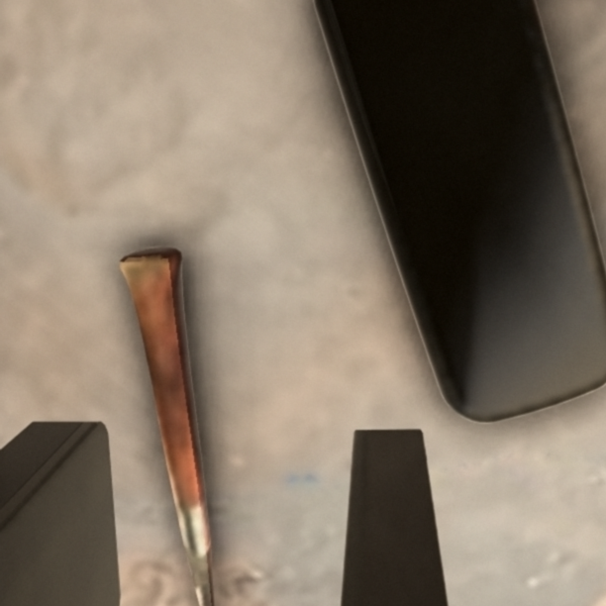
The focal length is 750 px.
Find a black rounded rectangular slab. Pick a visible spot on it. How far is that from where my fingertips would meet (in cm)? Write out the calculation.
Where the fingertips would meet: pixel (232, 519), depth ≈ 7.5 cm
Black rounded rectangular slab: pixel (398, 14), depth ≈ 15.5 cm
Ahead = object depth - fingertip depth = 15.5 - 7.5 = 8.0 cm
Right of the fingertips ≈ 1.9 cm
Down from the fingertips ≈ -7.9 cm
Straight-line distance = sqrt(ahead^2 + right^2 + down^2) = sqrt(8.0^2 + 1.9^2 + (-7.9)^2) = 11.4 cm
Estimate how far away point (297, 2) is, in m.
0.168
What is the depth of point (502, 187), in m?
0.164
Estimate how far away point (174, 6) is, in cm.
16.7
